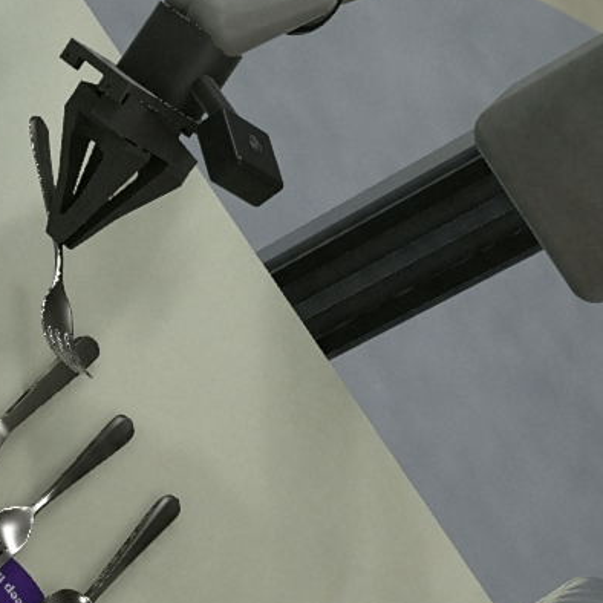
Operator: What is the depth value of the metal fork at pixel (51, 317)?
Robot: roughly 141 centimetres
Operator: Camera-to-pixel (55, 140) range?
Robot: roughly 159 centimetres
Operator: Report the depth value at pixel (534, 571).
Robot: roughly 306 centimetres
